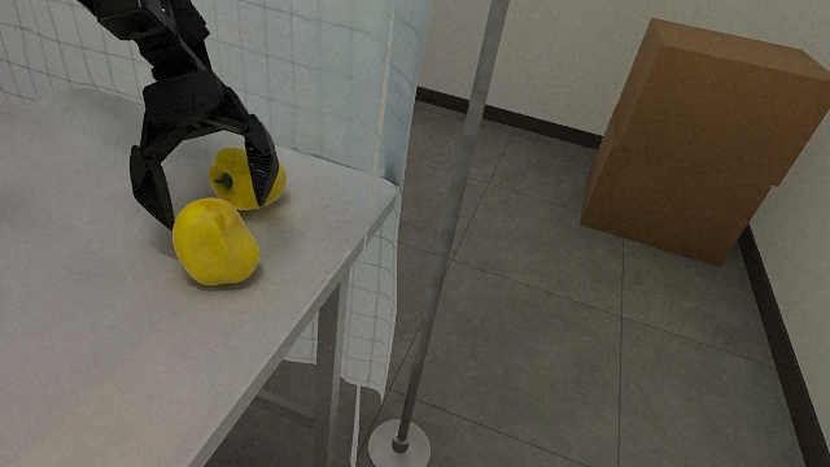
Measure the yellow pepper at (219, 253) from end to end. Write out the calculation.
Physical size ≈ 9.5 cm
Endpoints: (189, 203), (237, 282)
Size in pixels = √((237 − 189)² + (282 − 203)²) = 92 px
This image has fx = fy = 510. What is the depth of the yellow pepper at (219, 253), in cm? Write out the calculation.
Depth = focal length × physical size / size in pixels = 510 × 9.5 / 92 = 52.7 cm
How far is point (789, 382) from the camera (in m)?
1.540
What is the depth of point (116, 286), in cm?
53.5
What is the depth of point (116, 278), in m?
0.544
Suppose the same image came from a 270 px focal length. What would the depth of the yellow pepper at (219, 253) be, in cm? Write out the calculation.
Depth = focal length × physical size / size in pixels = 270 × 9.5 / 92 = 27.9 cm
